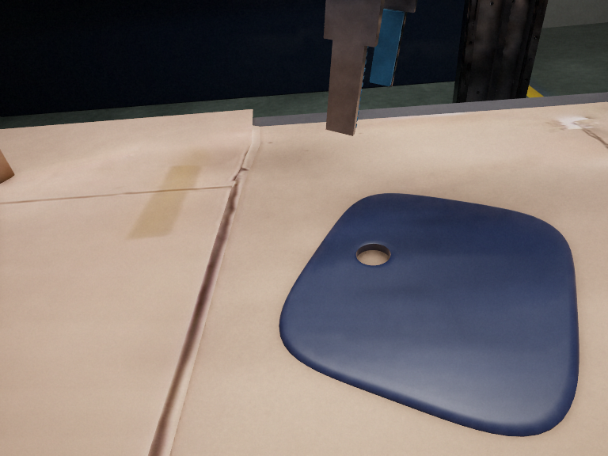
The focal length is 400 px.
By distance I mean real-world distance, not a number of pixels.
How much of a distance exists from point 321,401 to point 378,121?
0.468m

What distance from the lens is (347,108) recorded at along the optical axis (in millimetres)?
221

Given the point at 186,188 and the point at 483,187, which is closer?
the point at 483,187

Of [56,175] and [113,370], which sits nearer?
[113,370]

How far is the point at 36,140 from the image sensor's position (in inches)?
27.04

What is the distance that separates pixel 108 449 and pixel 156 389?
0.042 metres

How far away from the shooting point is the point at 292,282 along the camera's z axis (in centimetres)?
34.8

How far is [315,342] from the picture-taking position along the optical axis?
11.28 inches

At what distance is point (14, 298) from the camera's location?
35.9 centimetres

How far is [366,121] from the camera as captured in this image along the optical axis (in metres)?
0.624

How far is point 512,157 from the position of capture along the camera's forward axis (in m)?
0.489

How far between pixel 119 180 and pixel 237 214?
19.6cm

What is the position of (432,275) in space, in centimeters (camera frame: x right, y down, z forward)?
(10.3, 3.8, 32.1)

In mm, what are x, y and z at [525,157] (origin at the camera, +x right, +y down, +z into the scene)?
(267, -85, 484)

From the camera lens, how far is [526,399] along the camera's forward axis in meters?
0.238

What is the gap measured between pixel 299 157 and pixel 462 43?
0.494 metres

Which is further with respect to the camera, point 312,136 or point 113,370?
point 312,136

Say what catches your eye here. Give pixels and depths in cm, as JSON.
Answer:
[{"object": "navy panel", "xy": [485, 274], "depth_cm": 31.8}]
